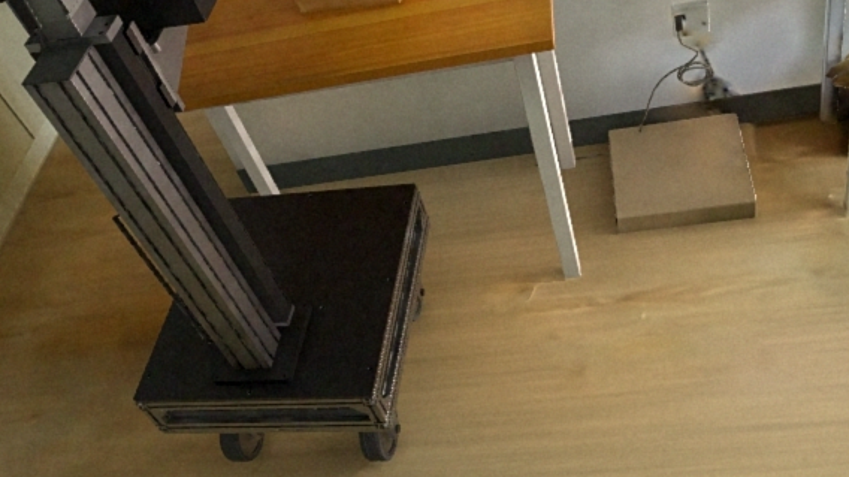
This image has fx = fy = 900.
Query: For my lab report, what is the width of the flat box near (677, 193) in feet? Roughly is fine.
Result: 1
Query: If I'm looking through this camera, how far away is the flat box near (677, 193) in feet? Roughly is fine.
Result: 7
